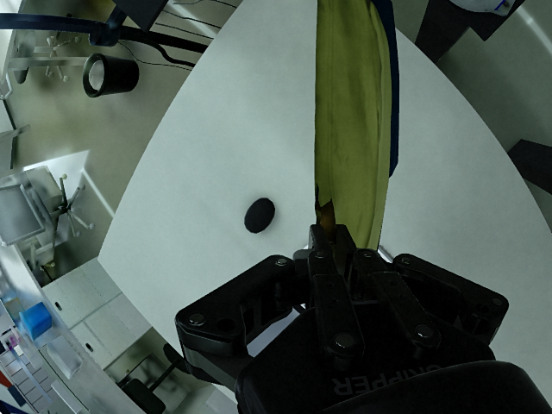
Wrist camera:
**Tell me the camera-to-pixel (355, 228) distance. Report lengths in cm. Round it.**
23

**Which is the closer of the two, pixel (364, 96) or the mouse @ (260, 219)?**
pixel (364, 96)

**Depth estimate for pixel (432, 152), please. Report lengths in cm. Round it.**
46

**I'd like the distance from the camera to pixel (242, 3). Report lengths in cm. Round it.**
49

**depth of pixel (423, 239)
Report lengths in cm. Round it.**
51

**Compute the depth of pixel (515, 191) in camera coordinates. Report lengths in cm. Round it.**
41

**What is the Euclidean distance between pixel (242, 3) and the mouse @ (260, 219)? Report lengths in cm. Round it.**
47

